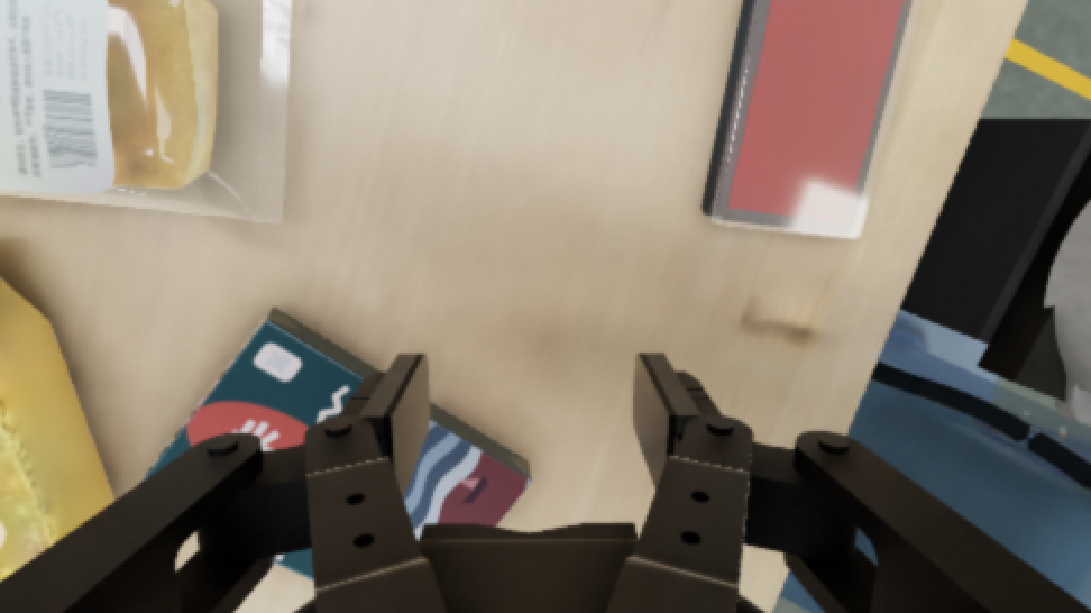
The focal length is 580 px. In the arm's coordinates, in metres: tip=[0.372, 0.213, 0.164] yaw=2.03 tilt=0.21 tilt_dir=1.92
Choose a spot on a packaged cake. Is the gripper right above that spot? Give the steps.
Packaged cake: at (66, 99)
Where the gripper would land: (477, 269)
Error right in the picture: about -0.130 m
Error up in the picture: about 0.073 m
Picture right, in the arm's axes = (cos(yaw), sin(yaw)) = (cos(2.03), sin(2.03)) = (-0.443, 0.896)
Picture up, in the arm's axes = (-sin(yaw), cos(yaw)) = (-0.896, -0.443)
Move = error right * picture right + error up * picture up = -0.130 * (-0.443, 0.896) + 0.073 * (-0.896, -0.443) = (-0.008, -0.149) m
Goal = tip + move = (0.372, 0.213) + (-0.008, -0.149) = (0.364, 0.064) m
Distance to move = sqrt((-0.008)^2 + (-0.149)^2) = 0.149 m
Lined up (within 0.02 m)? 0.149 >= 0.02, so no
